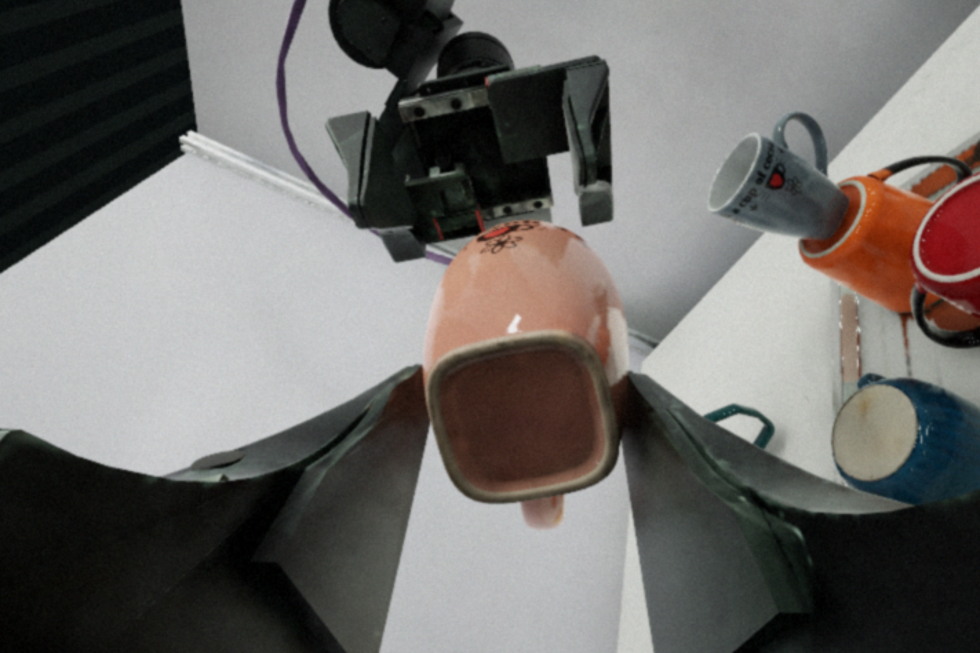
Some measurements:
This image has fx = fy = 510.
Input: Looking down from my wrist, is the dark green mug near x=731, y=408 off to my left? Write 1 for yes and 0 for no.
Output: 0
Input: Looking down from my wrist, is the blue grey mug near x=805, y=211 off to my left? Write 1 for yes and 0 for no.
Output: 0
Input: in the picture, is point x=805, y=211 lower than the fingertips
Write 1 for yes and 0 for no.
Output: 0.
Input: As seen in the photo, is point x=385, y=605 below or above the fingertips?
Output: In the photo, point x=385, y=605 is below the fingertips.
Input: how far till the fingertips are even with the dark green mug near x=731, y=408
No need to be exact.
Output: 0.18 metres along the approach axis.
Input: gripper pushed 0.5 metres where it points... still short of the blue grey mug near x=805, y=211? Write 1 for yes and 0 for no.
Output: 0
